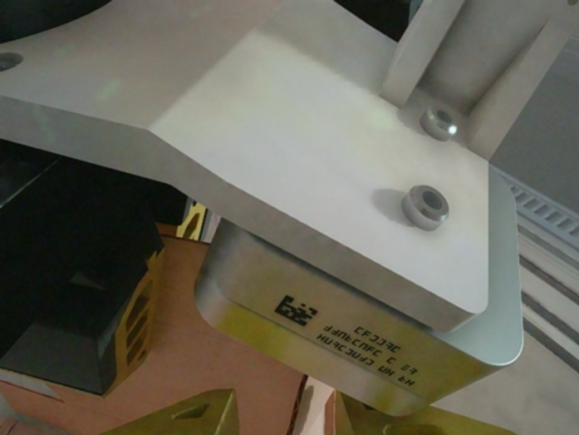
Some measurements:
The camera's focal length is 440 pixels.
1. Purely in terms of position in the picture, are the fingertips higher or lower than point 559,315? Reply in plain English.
In the picture, the fingertips appear lower than point 559,315.
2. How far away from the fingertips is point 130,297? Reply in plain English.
approx 4.0 centimeters
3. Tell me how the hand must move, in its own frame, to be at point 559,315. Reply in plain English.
In the end effector's own frame, reaching point 559,315 takes a move of 18.5 centimeters to the right, 10.4 centimeters down and 17.2 centimeters forward.
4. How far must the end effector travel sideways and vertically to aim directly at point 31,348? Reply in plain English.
Slide 5.3 centimeters to the left and 1.3 centimeters up.
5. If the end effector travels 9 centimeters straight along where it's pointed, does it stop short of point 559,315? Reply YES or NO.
YES
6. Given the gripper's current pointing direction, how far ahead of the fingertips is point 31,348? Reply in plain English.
That'd be 0.6 centimeters.
